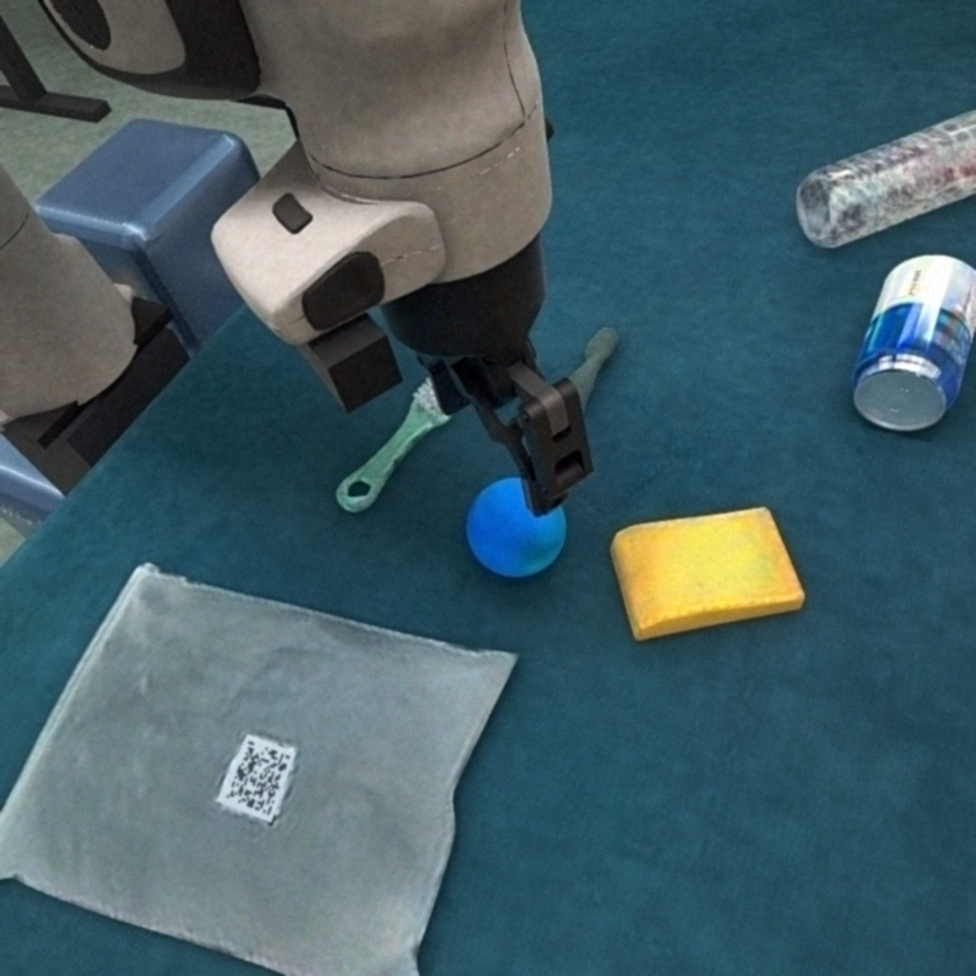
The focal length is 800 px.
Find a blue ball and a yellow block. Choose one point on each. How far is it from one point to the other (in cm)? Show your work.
Blue ball: at (494, 539), depth: about 49.5 cm
Yellow block: at (731, 573), depth: about 49.0 cm
Offset across the image: about 14.6 cm
Depth offset = 49.5 - 49.0 = 0.5 cm
Total distance = sqrt(offset across the image^2 + depth offset^2) = sqrt(14.6^2 + 0.5^2) = 14.6 cm
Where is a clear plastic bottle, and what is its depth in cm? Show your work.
Pixel: (946, 162)
Opposite edges: (879, 146), (907, 219)
Span in pixels = sqrt((907 - 879)^2 + (219 - 146)^2) = 78 px
Physical span: about 6.3 cm
Depth = focal length * physical span / span in pixels = 800 * 6.3 / 78 = 64.6 cm
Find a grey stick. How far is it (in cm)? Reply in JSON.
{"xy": [586, 383], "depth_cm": 60.4}
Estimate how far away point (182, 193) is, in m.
0.855
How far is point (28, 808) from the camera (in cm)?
48.3
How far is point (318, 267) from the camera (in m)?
0.273
